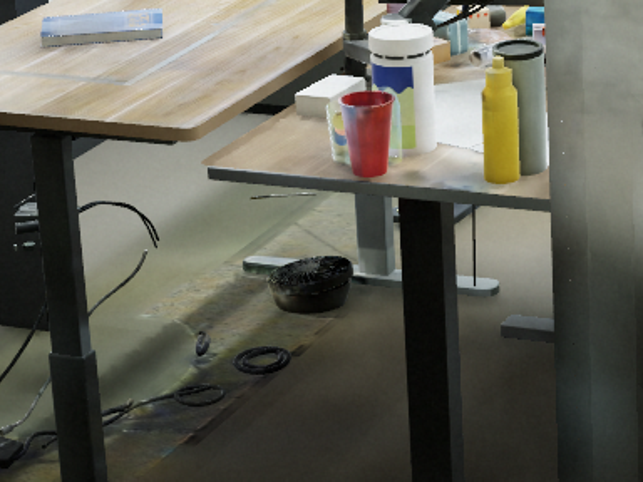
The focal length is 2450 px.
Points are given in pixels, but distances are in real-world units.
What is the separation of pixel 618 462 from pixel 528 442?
3.056ft

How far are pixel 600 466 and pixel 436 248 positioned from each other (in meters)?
0.47

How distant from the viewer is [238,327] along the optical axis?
18.841 feet

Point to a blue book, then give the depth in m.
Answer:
[126, 24], 4.909 m

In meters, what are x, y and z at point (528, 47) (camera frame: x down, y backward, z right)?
(-0.324, -4.110, 0.346)

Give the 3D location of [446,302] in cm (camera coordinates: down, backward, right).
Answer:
(10.7, -428.3, 21.8)

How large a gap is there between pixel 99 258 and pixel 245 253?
1.224 ft

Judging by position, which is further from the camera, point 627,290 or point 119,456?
point 119,456

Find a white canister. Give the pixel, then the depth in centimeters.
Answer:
(414,89), 423.4 centimeters

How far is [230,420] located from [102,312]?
0.76m

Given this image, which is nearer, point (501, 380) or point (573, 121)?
point (573, 121)

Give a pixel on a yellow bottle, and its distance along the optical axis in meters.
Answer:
[493,128], 4.075 meters

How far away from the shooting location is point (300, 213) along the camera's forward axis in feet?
21.25

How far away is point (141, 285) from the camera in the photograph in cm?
604.0

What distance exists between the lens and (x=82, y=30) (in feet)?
16.00

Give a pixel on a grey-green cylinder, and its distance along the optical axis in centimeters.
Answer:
(528,84), 407.8 centimeters

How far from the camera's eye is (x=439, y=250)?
4.25 m

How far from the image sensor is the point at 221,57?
4.72 metres

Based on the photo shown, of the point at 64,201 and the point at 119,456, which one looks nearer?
the point at 64,201

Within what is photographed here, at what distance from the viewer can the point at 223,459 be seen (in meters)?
5.06

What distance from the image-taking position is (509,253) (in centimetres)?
610.3

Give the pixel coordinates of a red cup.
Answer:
[369, 149]
